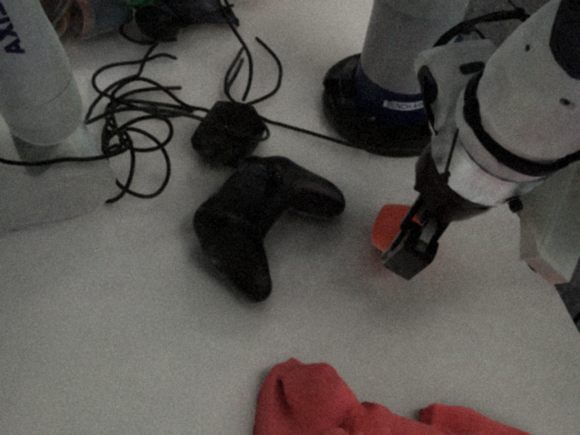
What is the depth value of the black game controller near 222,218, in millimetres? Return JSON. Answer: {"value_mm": 736}
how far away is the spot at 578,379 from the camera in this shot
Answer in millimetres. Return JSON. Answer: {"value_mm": 731}
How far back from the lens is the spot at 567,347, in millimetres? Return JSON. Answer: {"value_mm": 750}
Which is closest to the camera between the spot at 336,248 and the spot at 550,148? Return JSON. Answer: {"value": "spot at 550,148"}
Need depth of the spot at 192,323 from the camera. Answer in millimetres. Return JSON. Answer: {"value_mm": 727}
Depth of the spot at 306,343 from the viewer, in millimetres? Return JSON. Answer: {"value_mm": 725}
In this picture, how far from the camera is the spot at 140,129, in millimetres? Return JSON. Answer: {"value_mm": 865}
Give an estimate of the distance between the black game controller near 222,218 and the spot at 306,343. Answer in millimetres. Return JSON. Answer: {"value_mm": 138}
